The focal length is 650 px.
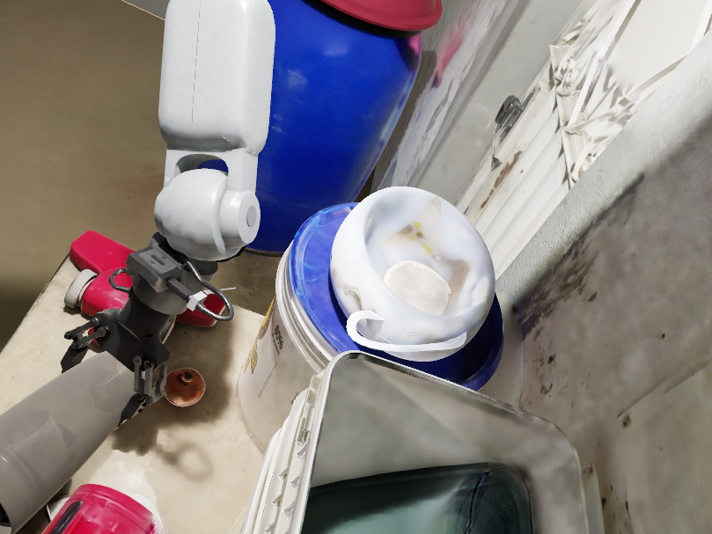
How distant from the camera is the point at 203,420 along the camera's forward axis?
85.9 cm

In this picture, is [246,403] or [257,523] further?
[246,403]

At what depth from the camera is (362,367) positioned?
0.542m

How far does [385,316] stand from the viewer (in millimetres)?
643

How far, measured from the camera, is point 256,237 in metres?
2.225

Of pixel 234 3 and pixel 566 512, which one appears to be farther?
pixel 234 3

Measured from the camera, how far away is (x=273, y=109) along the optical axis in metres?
1.845

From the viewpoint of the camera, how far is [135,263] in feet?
2.078

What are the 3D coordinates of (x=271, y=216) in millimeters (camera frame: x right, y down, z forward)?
(-277, -164, 2148)

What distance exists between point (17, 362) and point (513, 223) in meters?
0.986

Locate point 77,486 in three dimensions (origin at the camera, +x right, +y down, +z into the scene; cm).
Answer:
(-31.5, 24.8, 74.8)

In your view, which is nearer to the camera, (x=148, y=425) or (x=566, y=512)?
(x=566, y=512)

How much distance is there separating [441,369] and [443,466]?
0.111 m

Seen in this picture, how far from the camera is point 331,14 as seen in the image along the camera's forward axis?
168.2cm

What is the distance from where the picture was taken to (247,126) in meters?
0.640

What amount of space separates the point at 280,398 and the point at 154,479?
179 millimetres

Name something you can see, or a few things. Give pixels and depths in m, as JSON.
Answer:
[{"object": "rectangular tub", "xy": [424, 417], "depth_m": 0.585}, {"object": "clear grey dust canister", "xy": [72, 408], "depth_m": 0.701}, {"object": "white container", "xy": [361, 285], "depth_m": 0.652}, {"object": "round orange-brown produce", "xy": [182, 392], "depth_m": 0.832}]

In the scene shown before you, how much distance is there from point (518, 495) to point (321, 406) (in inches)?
8.72
